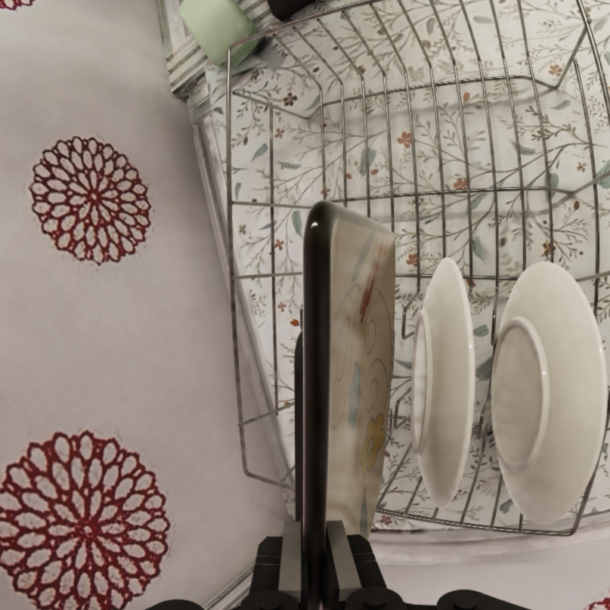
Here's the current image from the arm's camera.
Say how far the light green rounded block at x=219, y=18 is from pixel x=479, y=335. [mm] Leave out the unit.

517

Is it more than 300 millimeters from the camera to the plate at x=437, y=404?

no

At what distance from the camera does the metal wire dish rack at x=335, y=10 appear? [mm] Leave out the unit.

261

